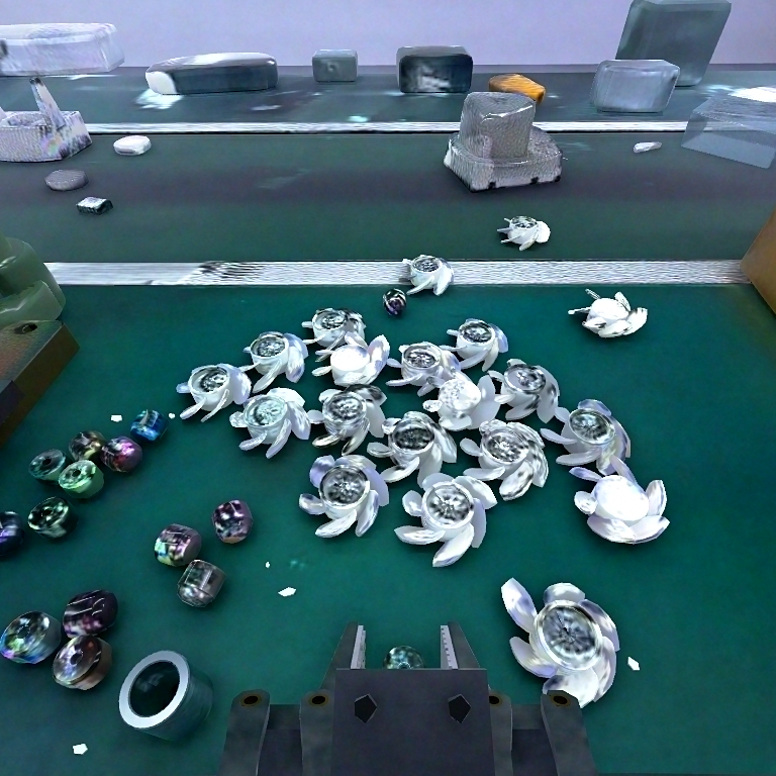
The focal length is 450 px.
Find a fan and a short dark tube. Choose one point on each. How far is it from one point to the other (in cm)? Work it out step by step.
Fan: at (565, 645), depth: about 19.4 cm
Short dark tube: at (183, 720), depth: about 17.2 cm
Difference across the image: about 15.6 cm
Depth difference = 19.4 - 17.2 = 2.2 cm
Total distance = sqrt(difference across the image^2 + depth difference^2) = sqrt(15.6^2 + 2.2^2) = 15.8 cm
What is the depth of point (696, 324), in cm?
36.8
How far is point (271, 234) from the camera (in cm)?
48.8
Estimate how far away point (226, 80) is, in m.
0.849
